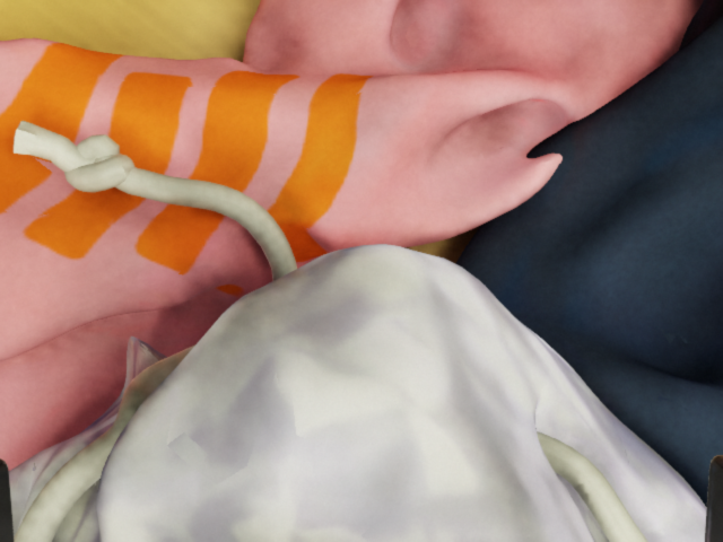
Query: Is the white cord at (x=112, y=168) nearer the camera than pixel (x=572, y=89), or is it the reverse?
[A] pixel (x=572, y=89)
[B] the white cord at (x=112, y=168)
Result: B
Query: Between pixel (x=284, y=521) and pixel (x=171, y=90), which is at greater depth?
[A] pixel (x=171, y=90)
[B] pixel (x=284, y=521)
Result: A
Query: Depth to pixel (x=562, y=73), please.
[A] 4 in
[B] 8 in
[C] 2 in
[D] 18 in
Result: B
Query: What distance separates pixel (x=627, y=256) from the camera?
[A] 5 in
[B] 8 in
Result: B
Query: Of the two, pixel (x=67, y=522) and pixel (x=364, y=460), which is closest to the camera?
[A] pixel (x=67, y=522)
[B] pixel (x=364, y=460)
Result: B
Query: From pixel (x=284, y=521), how far is the white cord at (x=112, y=168)?
[A] 3 in
[B] 8 in
[C] 5 in
[D] 12 in
Result: A
